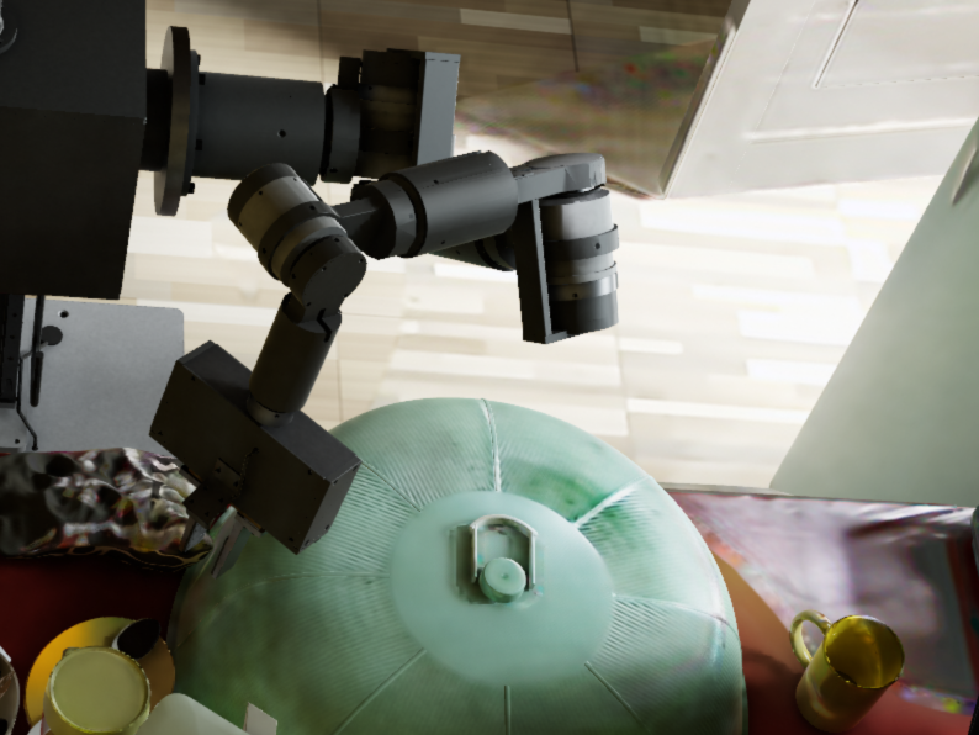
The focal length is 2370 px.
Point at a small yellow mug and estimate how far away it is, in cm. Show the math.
Position in the image: (856, 654)
Edges: (847, 616), (847, 729)
Span in the image = 729 - 616 = 113 px
True span ≈ 10.9 cm
Distance from the camera = focal length * true span / span in the image = 2370 * 10.9 / 113 = 228.6 cm
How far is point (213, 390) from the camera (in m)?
1.801
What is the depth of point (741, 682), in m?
2.101
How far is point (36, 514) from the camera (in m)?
2.085
